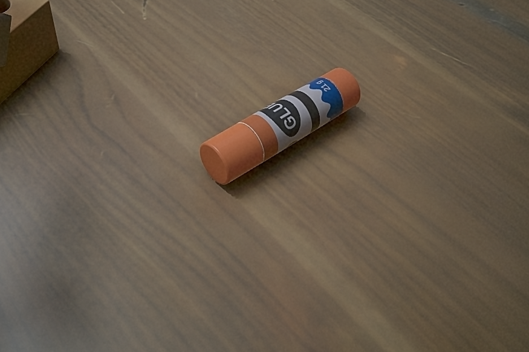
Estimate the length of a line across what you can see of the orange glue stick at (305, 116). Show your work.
True size ≈ 2.6 cm
Opposite edges: (291, 92), (314, 130)
Size in pixels = √((314 − 291)² + (130 − 92)²) = 44 px
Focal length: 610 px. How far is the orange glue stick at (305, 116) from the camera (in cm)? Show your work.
Distance = focal length × true size / size in pixels = 610 × 2.6 / 44 = 36.0 cm
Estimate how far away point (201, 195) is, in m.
0.331
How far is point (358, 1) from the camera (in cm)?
46.9
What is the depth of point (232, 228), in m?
0.317
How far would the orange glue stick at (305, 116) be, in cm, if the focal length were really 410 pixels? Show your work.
Distance = focal length × true size / size in pixels = 410 × 2.6 / 44 = 24.2 cm
